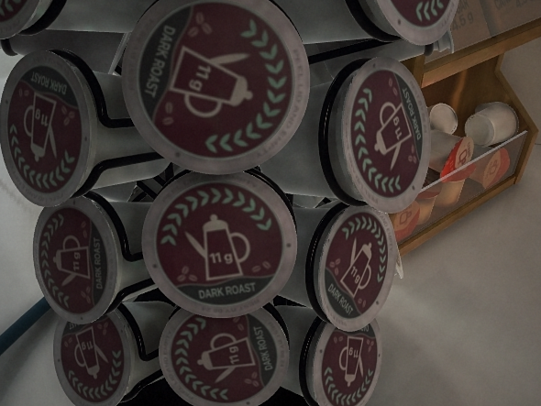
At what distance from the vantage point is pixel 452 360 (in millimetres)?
335

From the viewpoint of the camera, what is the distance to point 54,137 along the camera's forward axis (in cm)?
18.6

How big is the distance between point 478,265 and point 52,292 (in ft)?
0.914

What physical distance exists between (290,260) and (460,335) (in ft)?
0.652

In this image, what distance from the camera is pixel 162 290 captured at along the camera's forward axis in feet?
0.640

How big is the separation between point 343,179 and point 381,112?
0.024 metres

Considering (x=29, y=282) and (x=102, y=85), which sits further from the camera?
(x=29, y=282)

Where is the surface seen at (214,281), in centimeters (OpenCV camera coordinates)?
(-1.8, 2.6, 19.3)

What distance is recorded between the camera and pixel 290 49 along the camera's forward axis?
0.509ft

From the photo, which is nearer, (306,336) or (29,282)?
(306,336)

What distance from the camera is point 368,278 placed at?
231 mm

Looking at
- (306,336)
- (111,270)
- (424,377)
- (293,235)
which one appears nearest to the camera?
(293,235)

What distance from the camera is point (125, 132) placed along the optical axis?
194 millimetres

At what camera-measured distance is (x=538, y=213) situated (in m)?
0.444

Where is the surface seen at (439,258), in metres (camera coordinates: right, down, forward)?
(0.115, 0.038, 0.402)

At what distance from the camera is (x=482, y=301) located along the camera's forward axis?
371mm

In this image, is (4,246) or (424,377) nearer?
(424,377)

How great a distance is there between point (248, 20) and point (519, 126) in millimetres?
352

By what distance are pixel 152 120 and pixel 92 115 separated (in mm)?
31

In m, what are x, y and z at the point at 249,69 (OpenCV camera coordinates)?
(-0.005, -0.035, 0.156)

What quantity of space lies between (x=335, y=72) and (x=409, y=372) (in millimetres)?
184

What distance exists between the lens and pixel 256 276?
0.193 metres

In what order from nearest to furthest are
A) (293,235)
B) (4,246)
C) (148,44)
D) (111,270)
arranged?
(148,44) → (293,235) → (111,270) → (4,246)
